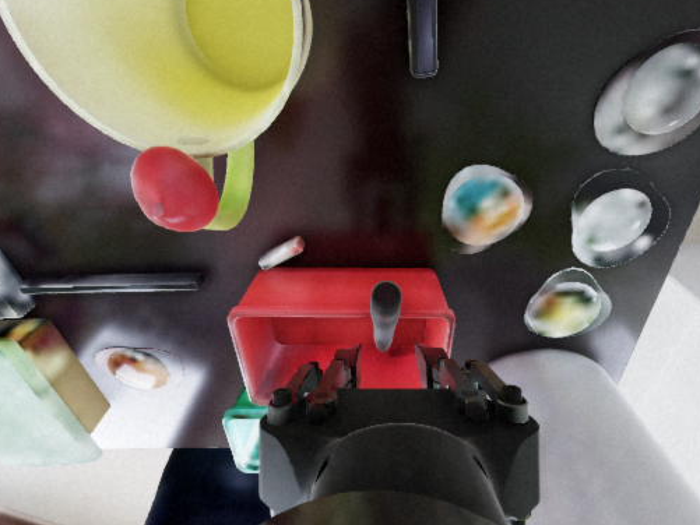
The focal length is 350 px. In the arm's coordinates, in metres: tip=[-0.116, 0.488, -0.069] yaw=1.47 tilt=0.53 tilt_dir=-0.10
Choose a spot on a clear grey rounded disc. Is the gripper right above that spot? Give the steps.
Clear grey rounded disc: at (605, 212)
Going straight down, the gripper lands at: (387, 335)
Offset right in the picture ≈ 0.153 m
Offset up in the picture ≈ 0.068 m
Picture right, in the arm's axes = (cos(yaw), sin(yaw)) = (cos(1.47), sin(1.47)) = (0.101, 0.995)
Picture up, in the arm's axes = (-sin(yaw), cos(yaw)) = (-0.995, 0.101)
Move = offset right × picture right + offset up × picture up = 0.153 × (0.101, 0.995) + 0.068 × (-0.995, 0.101) = (-0.052, 0.159) m
New position = tip + move = (-0.116, 0.488) + (-0.052, 0.159) = (-0.168, 0.647) m
Distance to move = √((-0.052)² + 0.159²) = 0.167 m
Lined up (within 0.02 m)? 0.167 ≥ 0.02, so no
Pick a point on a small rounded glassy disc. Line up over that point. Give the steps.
Small rounded glassy disc: at (572, 289)
Going straight down, the gripper lands at: (387, 335)
Offset right in the picture ≈ 0.145 m
Offset up in the picture ≈ 0.003 m
Picture right, in the arm's axes = (cos(yaw), sin(yaw)) = (cos(1.47), sin(1.47)) = (0.101, 0.995)
Picture up, in the arm's axes = (-sin(yaw), cos(yaw)) = (-0.995, 0.101)
Move = offset right × picture right + offset up × picture up = 0.145 × (0.101, 0.995) + 0.003 × (-0.995, 0.101) = (0.012, 0.145) m
New position = tip + move = (-0.116, 0.488) + (0.012, 0.145) = (-0.104, 0.633) m
Distance to move = √(0.012² + 0.145²) = 0.145 m
Lined up already (within 0.02 m)? 0.145 ≥ 0.02, so no
